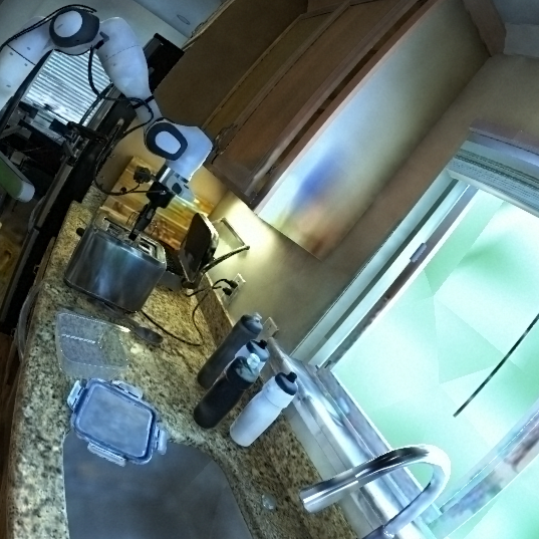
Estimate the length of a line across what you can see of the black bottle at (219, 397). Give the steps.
Real size ~ 7.2 cm
Opposite edges: (209, 389), (232, 409)
Size in pixels = sqrt((232 - 209)**2 + (409 - 389)**2) = 30 px
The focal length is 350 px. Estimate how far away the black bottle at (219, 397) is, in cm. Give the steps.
Distance = focal length * real size / size in pixels = 350 * 7.2 / 30 = 84.0 cm
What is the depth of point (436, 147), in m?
0.893
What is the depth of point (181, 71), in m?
1.280
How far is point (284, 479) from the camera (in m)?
0.816
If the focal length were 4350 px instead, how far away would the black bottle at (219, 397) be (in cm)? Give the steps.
Distance = focal length * real size / size in pixels = 4350 * 7.2 / 30 = 1044.0 cm
